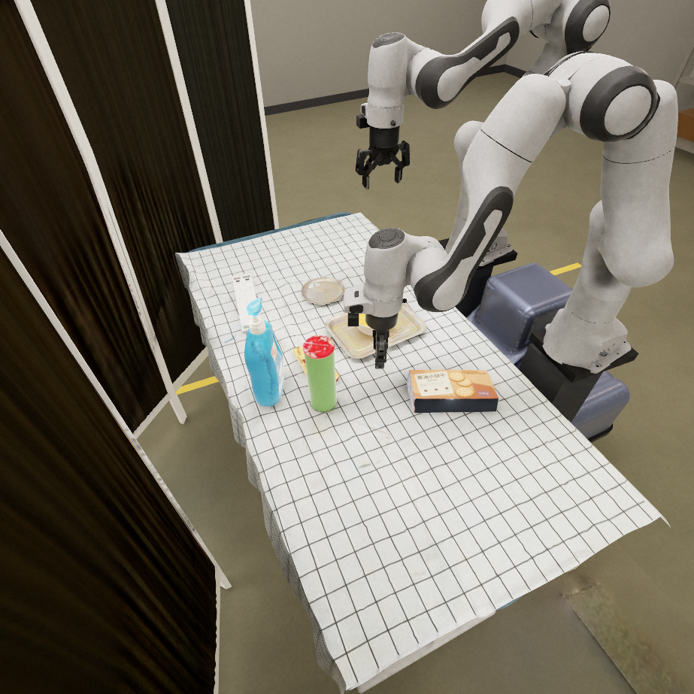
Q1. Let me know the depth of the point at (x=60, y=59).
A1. ~1.0 meters

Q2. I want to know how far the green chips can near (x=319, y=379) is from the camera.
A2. ~1.0 meters

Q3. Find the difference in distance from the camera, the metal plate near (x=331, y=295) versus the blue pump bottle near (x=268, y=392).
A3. ~0.4 meters

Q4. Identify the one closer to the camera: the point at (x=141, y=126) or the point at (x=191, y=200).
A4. the point at (x=141, y=126)

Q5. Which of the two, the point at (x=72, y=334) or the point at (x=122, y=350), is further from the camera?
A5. the point at (x=122, y=350)

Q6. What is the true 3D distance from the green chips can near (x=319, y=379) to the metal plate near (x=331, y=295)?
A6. ~0.5 meters

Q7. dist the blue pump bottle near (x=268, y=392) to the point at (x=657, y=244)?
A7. ~0.8 meters

